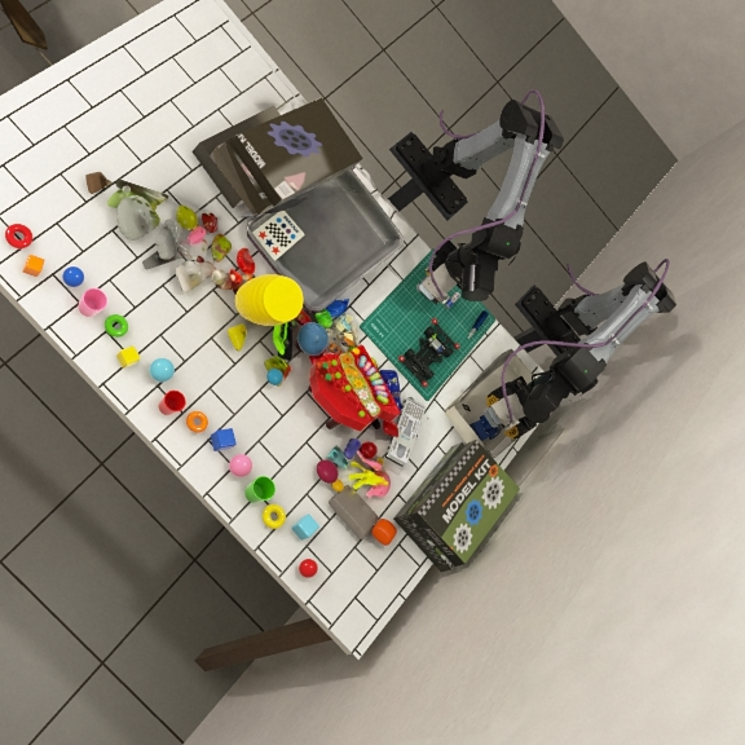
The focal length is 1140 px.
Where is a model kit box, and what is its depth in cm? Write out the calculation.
Pixel: (470, 514)
Opposite edges: (436, 479), (492, 525)
Size in pixels = √((492 - 436)² + (525 - 479)²) = 72 px
Actual size ≈ 15.1 cm
Depth = focal length · actual size / size in pixels = 1140 · 15.1 / 72 = 239.1 cm
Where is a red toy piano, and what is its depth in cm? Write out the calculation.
Pixel: (352, 374)
Opposite edges: (331, 353), (367, 426)
Size in pixels = √((367 - 331)² + (426 - 353)²) = 81 px
Actual size ≈ 16.7 cm
Depth = focal length · actual size / size in pixels = 1140 · 16.7 / 81 = 235.0 cm
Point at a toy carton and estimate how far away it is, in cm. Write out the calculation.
Pixel: (286, 150)
Opposite edges: (278, 116), (314, 186)
Size in pixels = √((314 - 278)² + (186 - 116)²) = 79 px
Actual size ≈ 15.3 cm
Depth = focal length · actual size / size in pixels = 1140 · 15.3 / 79 = 220.8 cm
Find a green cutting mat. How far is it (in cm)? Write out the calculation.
Pixel: (396, 336)
Opposite edges: (393, 289), (465, 358)
Size in pixels = √((465 - 393)² + (358 - 289)²) = 100 px
Actual size ≈ 22.2 cm
Depth = focal length · actual size / size in pixels = 1140 · 22.2 / 100 = 253.1 cm
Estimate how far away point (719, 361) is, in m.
2.228
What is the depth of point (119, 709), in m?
2.640
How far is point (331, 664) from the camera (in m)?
2.399
